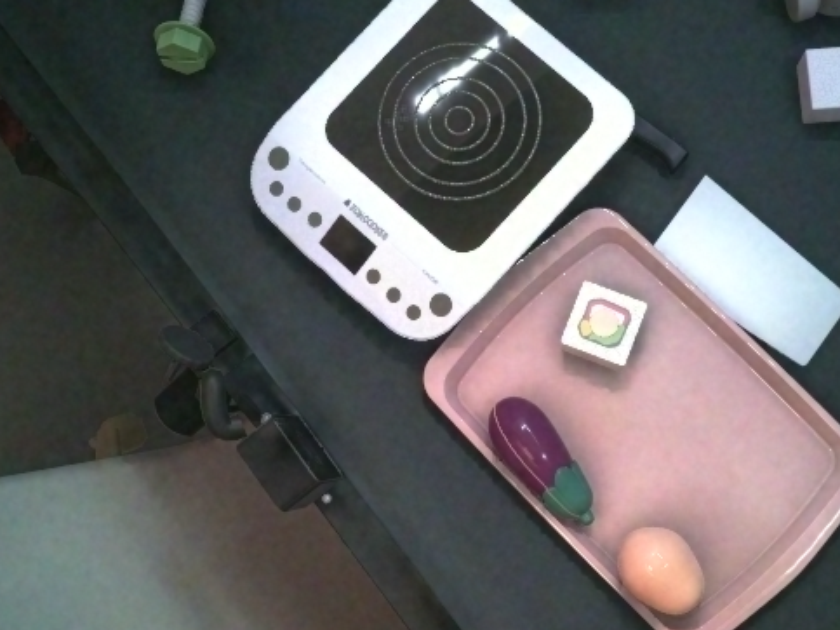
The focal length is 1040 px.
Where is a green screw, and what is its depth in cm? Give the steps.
Pixel: (193, 54)
Opposite edges: (156, 43), (206, 33)
Span in pixels = √((206 − 156)² + (43 − 33)²) = 51 px
Physical span ≈ 2.9 cm
Distance from the camera = focal length × physical span ÷ span in pixels = 1040 × 2.9 ÷ 51 = 59.1 cm
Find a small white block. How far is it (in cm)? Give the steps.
Pixel: (593, 331)
Opposite edges: (590, 360), (615, 292)
Span in pixels = √((615 − 590)² + (360 − 292)²) = 72 px
Physical span ≈ 3.9 cm
Distance from the camera = focal length × physical span ÷ span in pixels = 1040 × 3.9 ÷ 72 = 56.3 cm
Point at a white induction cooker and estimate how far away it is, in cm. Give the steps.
Pixel: (380, 150)
Opposite edges: (324, 271), (545, 29)
Span in pixels = √((545 − 324)² + (271 − 29)²) = 328 px
Physical span ≈ 18.3 cm
Distance from the camera = focal length × physical span ÷ span in pixels = 1040 × 18.3 ÷ 328 = 58.0 cm
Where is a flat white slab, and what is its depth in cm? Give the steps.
Pixel: (746, 272)
Opposite edges: (678, 212), (825, 337)
Span in pixels = √((825 − 678)² + (337 − 212)²) = 193 px
Physical span ≈ 10.8 cm
Distance from the camera = focal length × physical span ÷ span in pixels = 1040 × 10.8 ÷ 193 = 58.2 cm
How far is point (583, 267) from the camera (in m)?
0.592
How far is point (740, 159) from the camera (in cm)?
60.0
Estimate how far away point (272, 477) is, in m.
0.535
